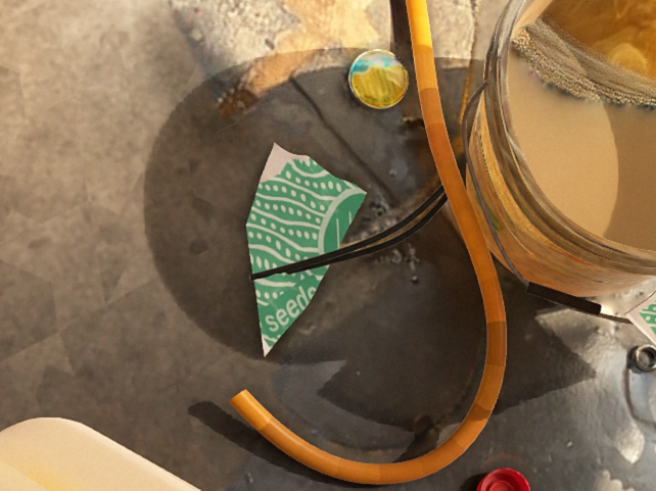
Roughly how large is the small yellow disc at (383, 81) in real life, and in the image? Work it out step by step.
Real span ≈ 5.2 cm
Edges: (351, 65), (405, 92)
Span in pixels = √((405 − 351)² + (92 − 65)²) = 60 px
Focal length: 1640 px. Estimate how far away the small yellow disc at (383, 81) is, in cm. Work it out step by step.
Depth = focal length × real span ÷ span in pixels = 1640 × 5.2 ÷ 60 = 142.1 cm
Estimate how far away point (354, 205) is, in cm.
138.5
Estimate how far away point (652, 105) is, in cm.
131.6
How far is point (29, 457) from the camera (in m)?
0.770
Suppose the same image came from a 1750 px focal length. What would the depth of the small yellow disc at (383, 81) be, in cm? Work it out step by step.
Depth = focal length × real span ÷ span in pixels = 1750 × 5.2 ÷ 60 = 151.7 cm
